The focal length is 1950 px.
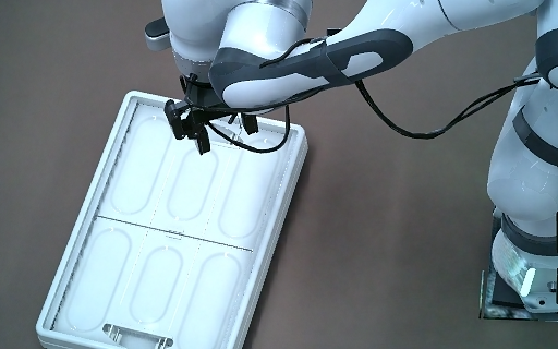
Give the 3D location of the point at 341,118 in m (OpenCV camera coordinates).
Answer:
(0.095, -0.085, 2.958)

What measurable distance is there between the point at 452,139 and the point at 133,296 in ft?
1.76

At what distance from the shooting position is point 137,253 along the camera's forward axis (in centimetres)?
283.3

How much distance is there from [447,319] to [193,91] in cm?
56.0

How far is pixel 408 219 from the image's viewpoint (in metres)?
2.86

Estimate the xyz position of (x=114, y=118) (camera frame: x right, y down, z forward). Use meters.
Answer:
(-0.252, -0.086, 2.992)

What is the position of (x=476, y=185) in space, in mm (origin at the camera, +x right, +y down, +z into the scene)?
(292, 17, 2880)

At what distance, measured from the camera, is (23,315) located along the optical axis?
2.83 m

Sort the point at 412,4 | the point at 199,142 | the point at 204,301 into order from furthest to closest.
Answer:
1. the point at 204,301
2. the point at 199,142
3. the point at 412,4

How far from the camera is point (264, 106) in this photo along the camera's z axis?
2296 mm

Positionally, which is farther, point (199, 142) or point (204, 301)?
point (204, 301)

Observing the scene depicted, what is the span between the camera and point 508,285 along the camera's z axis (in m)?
2.77

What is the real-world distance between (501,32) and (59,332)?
0.83 metres

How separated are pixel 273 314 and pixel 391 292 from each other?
0.17 metres

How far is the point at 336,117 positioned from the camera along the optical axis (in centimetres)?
296.0

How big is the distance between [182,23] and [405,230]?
2.117ft

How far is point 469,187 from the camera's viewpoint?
9.449 ft

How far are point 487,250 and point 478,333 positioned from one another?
13.3cm

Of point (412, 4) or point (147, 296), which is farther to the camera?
point (147, 296)

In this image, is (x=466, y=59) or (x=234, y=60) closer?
(x=234, y=60)

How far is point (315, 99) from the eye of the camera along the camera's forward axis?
9.772 ft

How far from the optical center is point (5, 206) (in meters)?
2.93

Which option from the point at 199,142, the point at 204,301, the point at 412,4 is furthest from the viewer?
the point at 204,301
